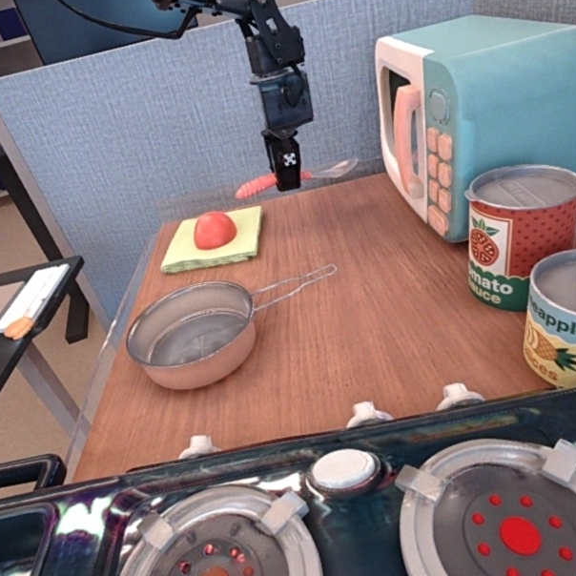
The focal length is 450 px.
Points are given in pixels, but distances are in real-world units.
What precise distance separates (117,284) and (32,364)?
0.801ft

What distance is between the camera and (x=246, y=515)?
0.19 m

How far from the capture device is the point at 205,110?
0.61 m

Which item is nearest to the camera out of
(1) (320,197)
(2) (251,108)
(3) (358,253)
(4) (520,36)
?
(4) (520,36)

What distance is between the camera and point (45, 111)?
0.65 m

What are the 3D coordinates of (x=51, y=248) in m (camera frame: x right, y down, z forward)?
(-0.937, -0.157, 1.785)

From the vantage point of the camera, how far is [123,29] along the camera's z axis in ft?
1.21

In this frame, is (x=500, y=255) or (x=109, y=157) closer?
(x=500, y=255)

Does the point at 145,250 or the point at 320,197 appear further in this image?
the point at 320,197

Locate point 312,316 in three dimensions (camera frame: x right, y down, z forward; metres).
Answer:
(0.019, 0.022, 0.362)

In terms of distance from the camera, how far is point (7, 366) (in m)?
0.41

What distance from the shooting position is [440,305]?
34.0 centimetres

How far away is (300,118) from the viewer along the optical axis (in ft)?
1.44

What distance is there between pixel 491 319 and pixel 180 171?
502 millimetres

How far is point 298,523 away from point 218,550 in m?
0.03

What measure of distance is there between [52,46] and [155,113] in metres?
1.37

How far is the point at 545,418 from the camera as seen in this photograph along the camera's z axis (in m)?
0.20
